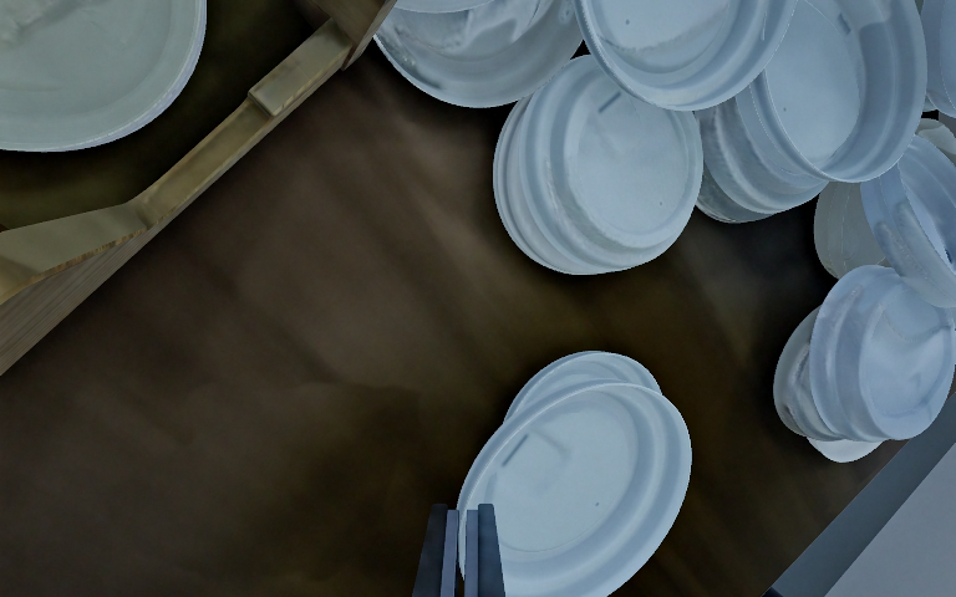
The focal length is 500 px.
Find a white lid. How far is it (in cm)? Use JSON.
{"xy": [594, 185], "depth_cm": 17.4}
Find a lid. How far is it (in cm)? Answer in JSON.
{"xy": [903, 342], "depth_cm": 23.9}
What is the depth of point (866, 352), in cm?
22.3
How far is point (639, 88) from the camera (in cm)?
16.3
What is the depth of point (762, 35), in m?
0.170
